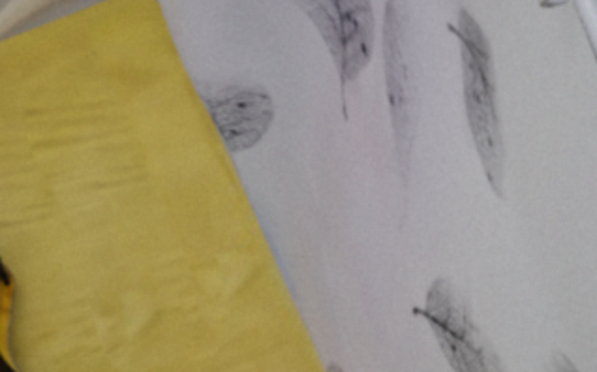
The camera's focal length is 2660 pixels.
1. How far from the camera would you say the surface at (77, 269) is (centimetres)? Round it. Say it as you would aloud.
One hundred ninety-five centimetres
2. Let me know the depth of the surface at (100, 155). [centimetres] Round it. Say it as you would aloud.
One hundred ninety-eight centimetres
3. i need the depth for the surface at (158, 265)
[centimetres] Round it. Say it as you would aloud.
One hundred ninety-six centimetres
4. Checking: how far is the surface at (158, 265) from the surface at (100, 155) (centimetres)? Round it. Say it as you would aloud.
Nine centimetres
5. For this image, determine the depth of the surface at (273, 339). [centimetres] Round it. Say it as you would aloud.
One hundred ninety-six centimetres
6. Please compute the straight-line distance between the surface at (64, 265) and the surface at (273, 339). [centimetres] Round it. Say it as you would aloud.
Sixteen centimetres
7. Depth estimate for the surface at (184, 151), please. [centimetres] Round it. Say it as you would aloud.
One hundred ninety-nine centimetres
